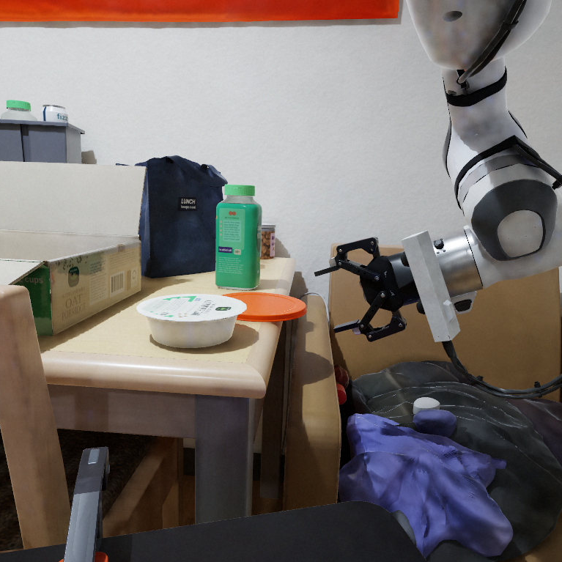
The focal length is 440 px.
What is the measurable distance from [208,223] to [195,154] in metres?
0.388

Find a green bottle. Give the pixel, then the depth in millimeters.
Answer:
(239, 264), 834 millimeters

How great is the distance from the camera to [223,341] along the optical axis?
539 millimetres

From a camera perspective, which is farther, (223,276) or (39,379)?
(223,276)

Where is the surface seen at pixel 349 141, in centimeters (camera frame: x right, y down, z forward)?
(20.0, -40.9, 128.4)

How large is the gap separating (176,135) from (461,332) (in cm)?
97.4

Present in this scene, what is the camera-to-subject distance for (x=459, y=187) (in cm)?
53.0

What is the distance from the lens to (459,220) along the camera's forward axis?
1306 mm

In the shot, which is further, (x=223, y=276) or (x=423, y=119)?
(x=423, y=119)

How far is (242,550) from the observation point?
0.276m

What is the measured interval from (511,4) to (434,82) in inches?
40.38

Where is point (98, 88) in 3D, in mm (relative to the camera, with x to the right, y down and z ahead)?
(-543, -574, 1301)

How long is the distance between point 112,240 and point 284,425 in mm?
928

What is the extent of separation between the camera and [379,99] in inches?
49.50

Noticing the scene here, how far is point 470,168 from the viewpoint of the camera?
1.672 ft

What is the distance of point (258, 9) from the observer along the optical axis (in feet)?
4.016

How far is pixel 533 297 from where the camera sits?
1.099m

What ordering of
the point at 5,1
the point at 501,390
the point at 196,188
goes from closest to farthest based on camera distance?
the point at 501,390 → the point at 196,188 → the point at 5,1
